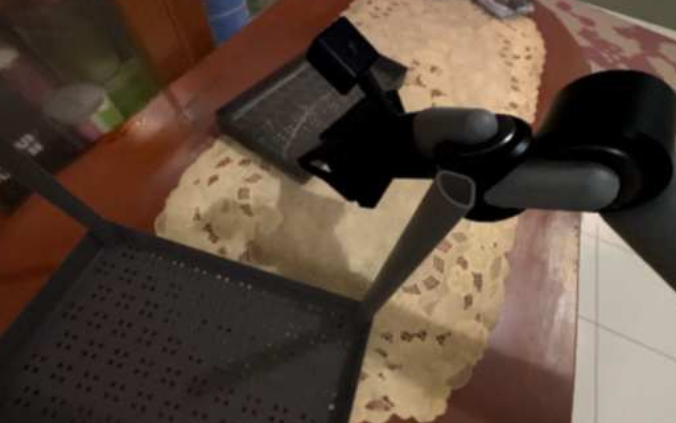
1. Judging from the image, how far is the dark grey perforated tray at x=3, y=414 from the point at x=145, y=385?
about 9.9 cm
2. i need the depth for the point at x=498, y=217
about 19.1 cm
3. From the viewpoint of this shot, is the dark grey leg pole at x=431, y=231 under 15 cm away?
yep
4. Next, the distance between the dark grey leg pole at x=431, y=231 and the point at x=313, y=138.
about 36.8 cm
5. How far away does the dark grey perforated tray at x=3, y=414 sit from the point where this was shot?
about 24.7 cm
6. Between the point at x=222, y=409 and the point at x=313, y=138, which is at greater depth?
the point at x=313, y=138
7. The point at x=341, y=385 and the point at x=600, y=98: which one is nearer to the camera?
the point at x=600, y=98
8. Give me the depth of the point at x=394, y=119.
about 24.5 cm
